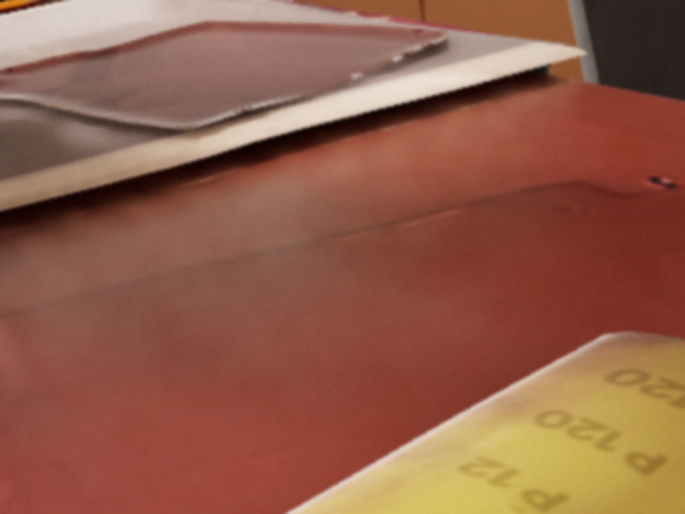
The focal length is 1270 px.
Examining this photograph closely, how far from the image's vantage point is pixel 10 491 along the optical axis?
0.22 m

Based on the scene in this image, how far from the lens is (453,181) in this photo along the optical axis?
14.09 inches

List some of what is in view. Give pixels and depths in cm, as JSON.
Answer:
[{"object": "thin flat sheet", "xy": [278, 55], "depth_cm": 50.4}]

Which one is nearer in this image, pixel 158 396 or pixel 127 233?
pixel 158 396

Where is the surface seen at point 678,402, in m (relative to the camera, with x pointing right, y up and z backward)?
(0.047, -0.021, -0.184)

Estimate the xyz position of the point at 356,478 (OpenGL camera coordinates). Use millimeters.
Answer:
(2, -32, -185)

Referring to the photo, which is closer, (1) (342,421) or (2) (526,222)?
(1) (342,421)

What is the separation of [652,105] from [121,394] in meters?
0.22

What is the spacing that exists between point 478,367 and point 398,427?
2.7cm

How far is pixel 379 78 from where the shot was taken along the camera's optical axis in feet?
1.49

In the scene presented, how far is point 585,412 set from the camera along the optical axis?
185 mm

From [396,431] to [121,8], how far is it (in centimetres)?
50.7

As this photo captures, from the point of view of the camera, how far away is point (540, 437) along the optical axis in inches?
7.10

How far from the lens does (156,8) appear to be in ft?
2.20

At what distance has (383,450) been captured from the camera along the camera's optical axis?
0.719 feet

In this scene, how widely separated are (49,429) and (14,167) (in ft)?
0.58

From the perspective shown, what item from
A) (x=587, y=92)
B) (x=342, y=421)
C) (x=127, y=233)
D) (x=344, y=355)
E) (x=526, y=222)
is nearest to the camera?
(x=342, y=421)

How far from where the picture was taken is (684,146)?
36.4cm
